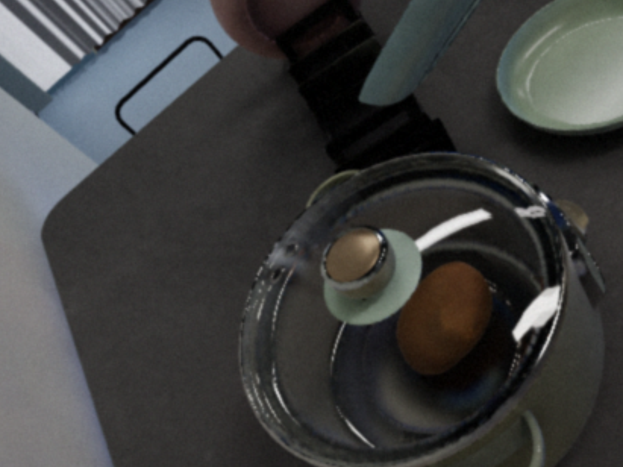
| distance camera to the clear steamer lid | 38 centimeters |
| width of the clear steamer lid in scene | 23 centimeters |
| camera depth of the blue plate at (397, 73) | 38 centimeters |
| est. distance the clear steamer lid at (431, 281) to the blue plate at (397, 73) | 13 centimeters |
